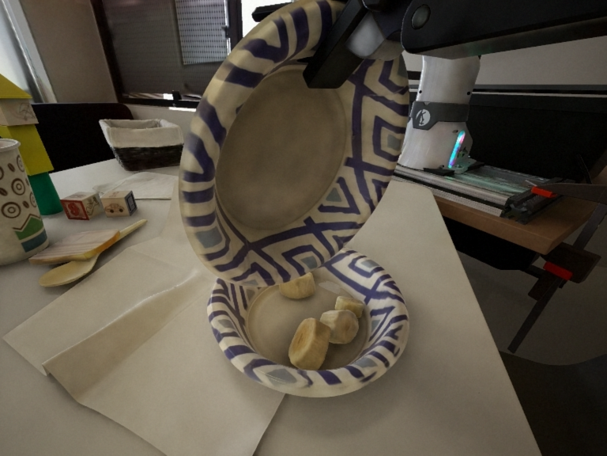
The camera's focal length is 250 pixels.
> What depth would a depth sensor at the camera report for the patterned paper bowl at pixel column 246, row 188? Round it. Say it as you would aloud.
fifteen centimetres
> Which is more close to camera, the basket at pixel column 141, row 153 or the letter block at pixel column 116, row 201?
the letter block
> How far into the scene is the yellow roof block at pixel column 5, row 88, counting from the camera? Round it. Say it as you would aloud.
twenty-nine centimetres
